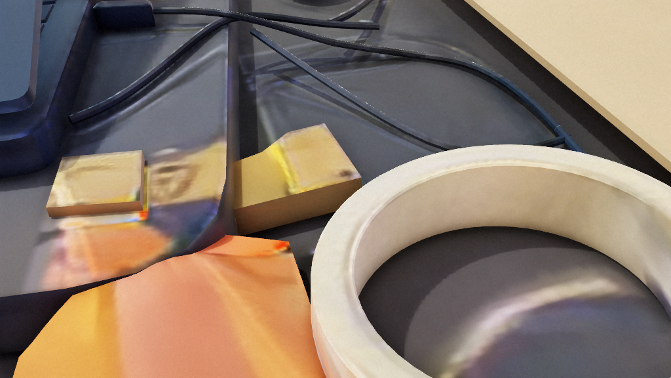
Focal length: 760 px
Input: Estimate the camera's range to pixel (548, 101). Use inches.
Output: Around 10.7 inches.
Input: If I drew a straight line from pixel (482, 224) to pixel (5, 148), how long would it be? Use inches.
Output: Around 5.4 inches.
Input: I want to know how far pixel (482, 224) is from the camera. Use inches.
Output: Around 8.5 inches.
